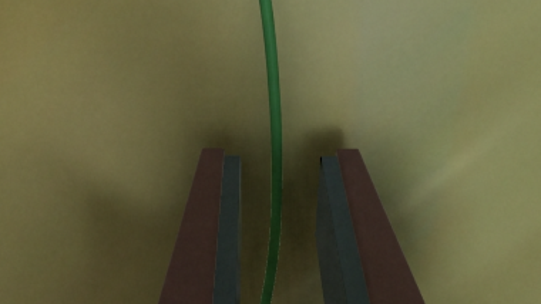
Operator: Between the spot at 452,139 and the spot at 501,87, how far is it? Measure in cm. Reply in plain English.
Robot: A string stretched from the spot at 501,87 to the spot at 452,139 would measure 1.4 centimeters.
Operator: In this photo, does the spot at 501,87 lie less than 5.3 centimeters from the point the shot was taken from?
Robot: no
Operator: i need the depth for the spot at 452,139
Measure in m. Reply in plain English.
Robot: From the viewpoint of this photo, the spot at 452,139 is 0.129 meters away.
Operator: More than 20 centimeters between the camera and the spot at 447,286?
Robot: no
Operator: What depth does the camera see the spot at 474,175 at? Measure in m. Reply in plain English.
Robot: Looking through the camera, the spot at 474,175 is about 0.132 meters away.
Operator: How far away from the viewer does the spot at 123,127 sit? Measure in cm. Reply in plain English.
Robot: The spot at 123,127 sits 12.7 centimeters from the camera.
